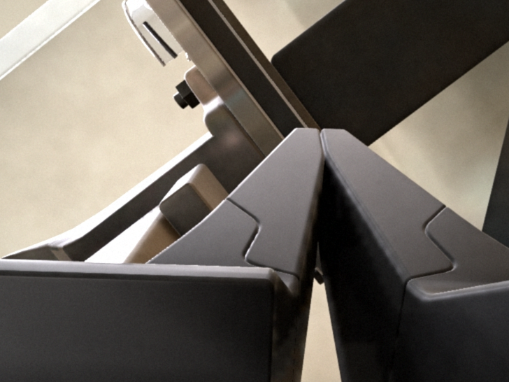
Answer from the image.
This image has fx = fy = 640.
### In the tool frame, what is the left/right and up/down move toward the spot at pixel (x=257, y=161), in cm?
To center the spot at pixel (x=257, y=161) on the tool axis, the gripper moves 1.8 cm to the left and 10.3 cm down.

### What's the depth of the spot at pixel (x=257, y=161) in this frame, in cm?
The distance from the camera to the spot at pixel (x=257, y=161) is 31.7 cm.

### Self-check: in my camera frame, up or down to aim at the spot at pixel (x=189, y=201)?
In this camera frame, the fingers aim at the spot at pixel (x=189, y=201) once they move down.

### Still short of the spot at pixel (x=189, y=201) after the jaws advance 28 cm straight ahead?
no

### With respect to the gripper, is the spot at pixel (x=238, y=151) located on the left or on the right?
With respect to the fingers, the spot at pixel (x=238, y=151) is located on the left.

### On which side, left or right, of the fingers is the spot at pixel (x=189, y=201)?
With the gripper as reference, the spot at pixel (x=189, y=201) sits to the left.

### How far must the end effector move forward until its tips are level with the spot at pixel (x=238, y=151), in cm?
The along-axis distance from the fingertips to the spot at pixel (x=238, y=151) works out to 18.1 cm.

